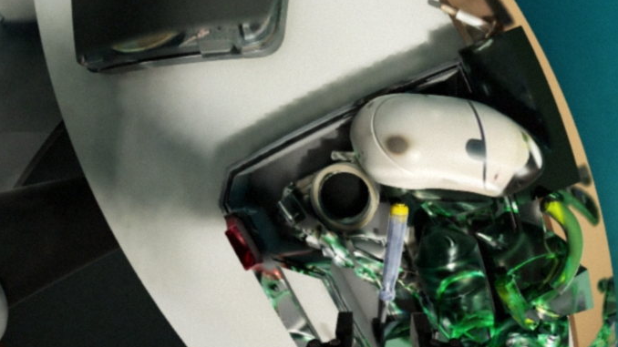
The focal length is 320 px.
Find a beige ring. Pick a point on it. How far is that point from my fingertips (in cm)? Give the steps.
Where the fingertips would meet: at (382, 322), depth ≈ 17.5 cm
Beige ring: at (335, 226), depth ≈ 23.2 cm
Forward = object depth − fingertip depth = 23.2 − 17.5 = 5.7 cm
Right of the fingertips ≈ -2.8 cm
Down from the fingertips ≈ -5.3 cm
Straight-line distance = √(forward² + right² + down²) = √(5.7² + (-2.8)² + (-5.3)²) = 8.3 cm
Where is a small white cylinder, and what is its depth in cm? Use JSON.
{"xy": [457, 13], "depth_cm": 20.9}
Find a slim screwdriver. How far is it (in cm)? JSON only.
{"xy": [386, 290], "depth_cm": 25.7}
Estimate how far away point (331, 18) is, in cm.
23.3
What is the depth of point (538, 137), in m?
0.201
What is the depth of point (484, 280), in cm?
22.8
